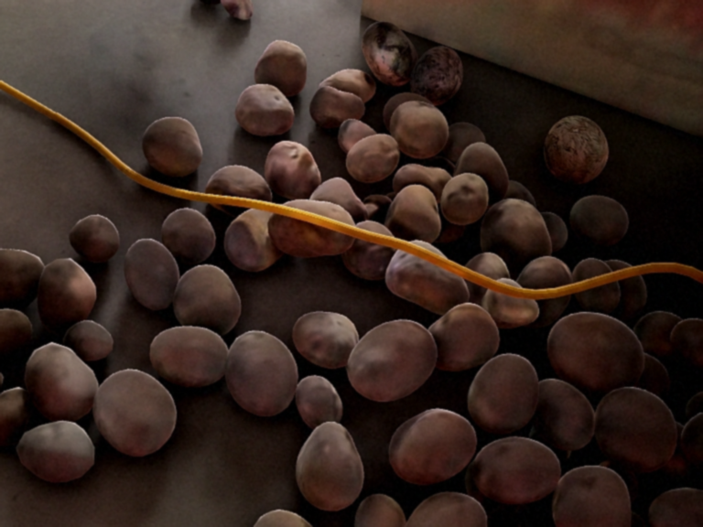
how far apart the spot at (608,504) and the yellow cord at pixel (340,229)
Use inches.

approx 7.8 in

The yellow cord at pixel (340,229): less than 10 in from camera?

No.

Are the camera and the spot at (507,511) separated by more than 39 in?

No.

